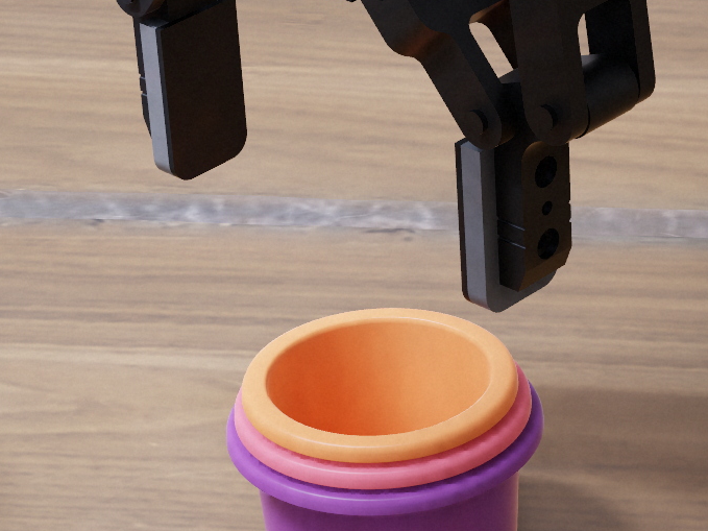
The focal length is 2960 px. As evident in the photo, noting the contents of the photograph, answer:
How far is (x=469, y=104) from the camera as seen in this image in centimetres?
56.5

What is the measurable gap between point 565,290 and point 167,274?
10.7cm

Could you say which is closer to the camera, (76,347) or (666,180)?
(76,347)

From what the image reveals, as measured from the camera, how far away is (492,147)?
56.5 centimetres

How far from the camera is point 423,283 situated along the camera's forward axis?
77.6 cm

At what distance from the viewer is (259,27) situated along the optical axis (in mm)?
927

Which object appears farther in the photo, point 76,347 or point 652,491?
point 76,347

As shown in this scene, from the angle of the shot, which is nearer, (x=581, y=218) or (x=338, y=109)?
(x=581, y=218)

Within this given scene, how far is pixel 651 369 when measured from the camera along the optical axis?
72.9 cm

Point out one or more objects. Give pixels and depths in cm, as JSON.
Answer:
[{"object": "orange cup", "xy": [403, 363], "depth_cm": 65.9}]

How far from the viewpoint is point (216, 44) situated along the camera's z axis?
0.64 meters

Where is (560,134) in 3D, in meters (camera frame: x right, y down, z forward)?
(0.038, -0.024, 0.550)

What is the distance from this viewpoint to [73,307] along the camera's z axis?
0.78 meters

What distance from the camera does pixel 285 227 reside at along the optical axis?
80.8cm

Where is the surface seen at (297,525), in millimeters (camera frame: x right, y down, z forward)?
(-12, 55, 626)

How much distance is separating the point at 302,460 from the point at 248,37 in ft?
1.07

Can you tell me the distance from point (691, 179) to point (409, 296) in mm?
97
